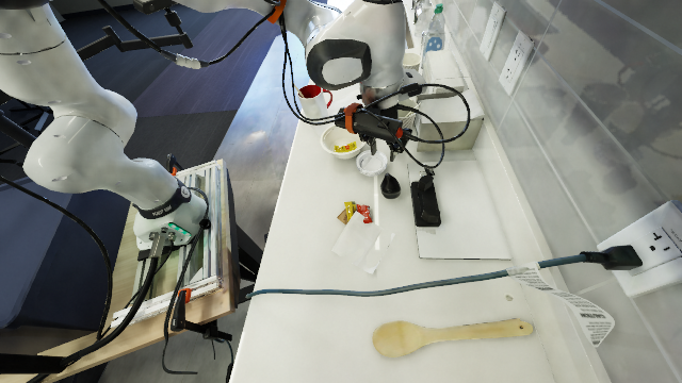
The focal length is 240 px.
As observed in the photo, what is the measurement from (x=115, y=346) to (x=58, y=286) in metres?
0.20

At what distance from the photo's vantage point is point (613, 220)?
1.068 ft

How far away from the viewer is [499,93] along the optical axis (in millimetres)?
614

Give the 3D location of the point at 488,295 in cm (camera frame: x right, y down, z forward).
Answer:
(30.7, 21.6, 50.8)

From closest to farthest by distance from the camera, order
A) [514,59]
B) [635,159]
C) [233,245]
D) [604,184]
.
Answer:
1. [635,159]
2. [604,184]
3. [514,59]
4. [233,245]

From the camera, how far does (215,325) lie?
703 millimetres

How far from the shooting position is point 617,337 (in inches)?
12.73

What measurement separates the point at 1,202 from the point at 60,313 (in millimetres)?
449

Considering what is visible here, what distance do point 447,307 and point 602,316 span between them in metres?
0.25

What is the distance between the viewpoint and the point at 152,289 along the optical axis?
679mm

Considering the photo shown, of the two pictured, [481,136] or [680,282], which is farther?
[481,136]

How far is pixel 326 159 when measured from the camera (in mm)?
807

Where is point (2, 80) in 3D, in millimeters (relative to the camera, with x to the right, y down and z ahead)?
(-493, -162, 356)

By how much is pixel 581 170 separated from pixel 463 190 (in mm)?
289

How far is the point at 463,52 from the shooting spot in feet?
2.81

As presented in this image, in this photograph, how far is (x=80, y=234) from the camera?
2.231ft

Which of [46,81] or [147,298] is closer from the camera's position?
[46,81]
